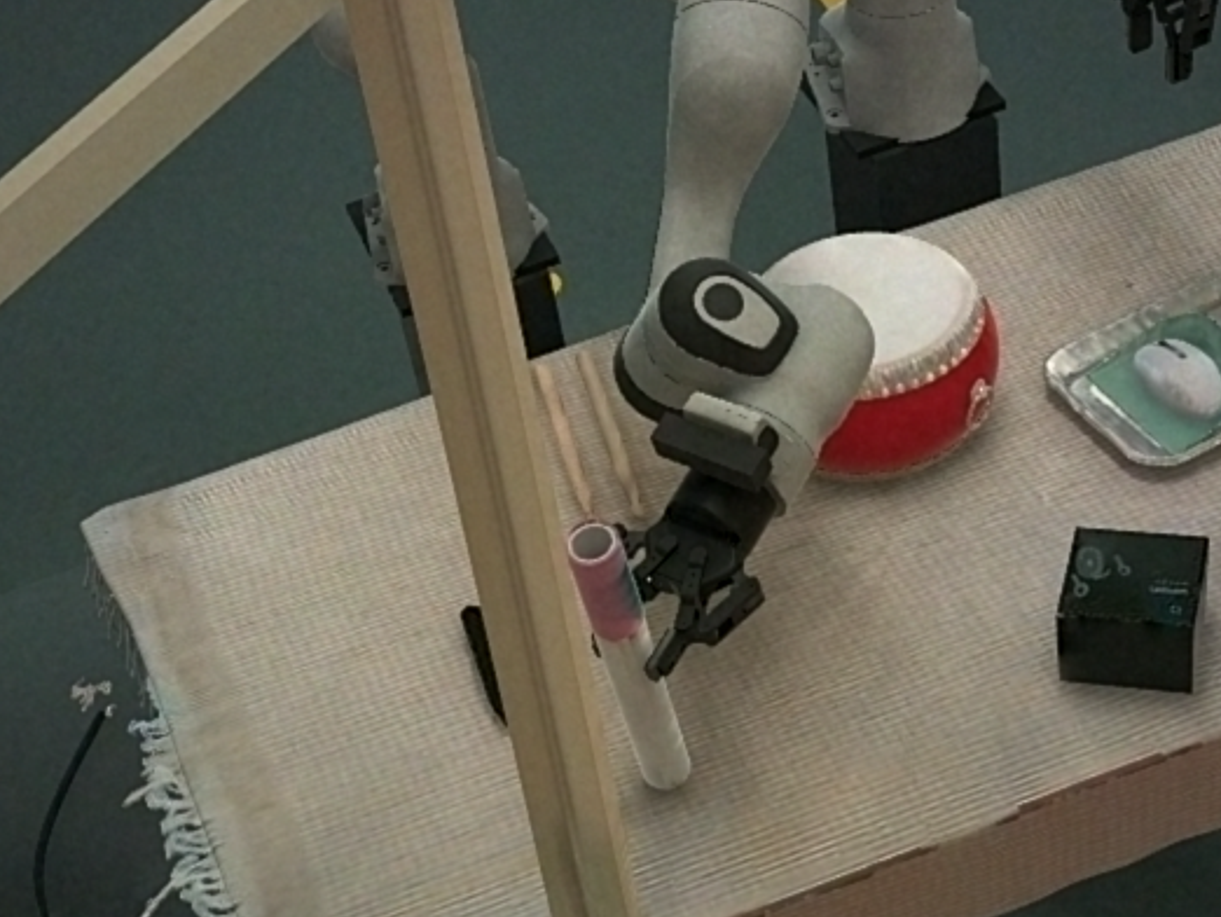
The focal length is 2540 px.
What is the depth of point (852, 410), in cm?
220.1
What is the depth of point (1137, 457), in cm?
222.7
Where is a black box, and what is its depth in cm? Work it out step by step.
Location: (1130, 623)
Edges: (1123, 687), (1138, 531)
Apparent size = sqrt((1138 - 1123)**2 + (687 - 531)**2) = 157 px
True size ~ 12.8 cm
Distance from the camera = focal length * true size / apparent size = 2540 * 12.8 / 157 = 207.1 cm
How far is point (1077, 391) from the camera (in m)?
2.327
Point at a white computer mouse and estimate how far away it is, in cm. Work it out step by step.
Location: (1184, 368)
Edges: (1159, 402), (1205, 355)
Apparent size = sqrt((1205 - 1159)**2 + (402 - 355)**2) = 66 px
True size ~ 5.8 cm
Distance from the camera = focal length * true size / apparent size = 2540 * 5.8 / 66 = 223.2 cm
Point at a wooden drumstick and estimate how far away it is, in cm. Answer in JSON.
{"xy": [557, 410], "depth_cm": 238.3}
